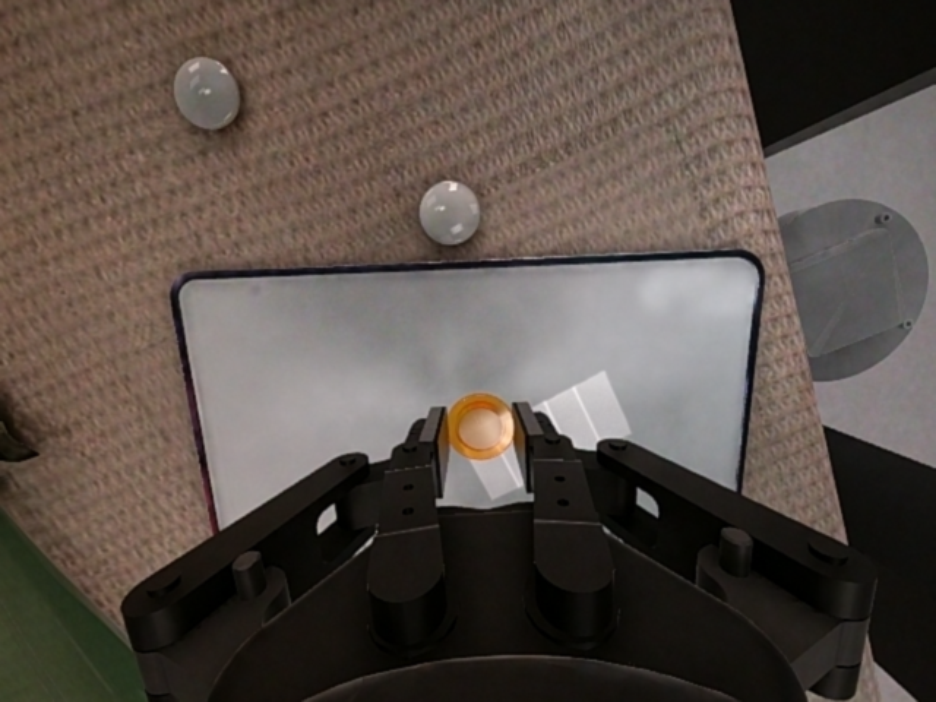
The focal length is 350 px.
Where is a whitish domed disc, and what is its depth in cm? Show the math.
Position in the image: (449, 223)
Edge pixels: (449, 181), (449, 244)
Span in the image = 244 - 181 = 63 px
Real span: about 2.9 cm
Depth = focal length * real span / span in the image = 350 * 2.9 / 63 = 16.1 cm
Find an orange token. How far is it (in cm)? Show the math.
Position in the image: (467, 424)
Edge pixels: (477, 393), (483, 459)
Span in the image = sqrt((483 - 477)^2 + (459 - 393)^2) = 66 px
Real span: about 3.0 cm
Depth = focal length * real span / span in the image = 350 * 3.0 / 66 = 15.9 cm
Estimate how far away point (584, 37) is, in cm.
16.3
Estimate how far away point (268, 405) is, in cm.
19.0
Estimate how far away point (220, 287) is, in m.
0.179
